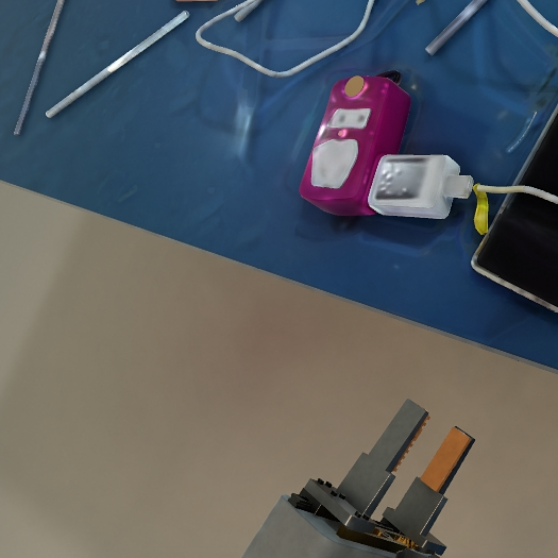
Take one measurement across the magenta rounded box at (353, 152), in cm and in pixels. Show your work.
True size ≈ 10.6 cm
Endpoints: (334, 214), (380, 73)
Size in pixels = √((380 − 334)² + (214 − 73)²) = 148 px
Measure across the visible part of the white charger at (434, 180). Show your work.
True size ≈ 4.2 cm
Endpoints: (427, 217), (439, 155)
Size in pixels = √((439 − 427)² + (217 − 155)²) = 63 px
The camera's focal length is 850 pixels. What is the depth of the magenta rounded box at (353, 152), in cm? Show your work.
Depth = focal length × true size / size in pixels = 850 × 10.6 / 148 = 60.9 cm
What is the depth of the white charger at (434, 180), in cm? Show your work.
Depth = focal length × true size / size in pixels = 850 × 4.2 / 63 = 56.7 cm
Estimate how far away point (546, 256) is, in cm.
50.9
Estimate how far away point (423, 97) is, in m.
0.621
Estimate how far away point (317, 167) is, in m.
0.609
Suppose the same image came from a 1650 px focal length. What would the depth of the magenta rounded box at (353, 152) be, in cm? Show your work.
Depth = focal length × true size / size in pixels = 1650 × 10.6 / 148 = 118.2 cm
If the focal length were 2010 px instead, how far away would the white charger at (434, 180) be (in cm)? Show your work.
Depth = focal length × true size / size in pixels = 2010 × 4.2 / 63 = 134.0 cm
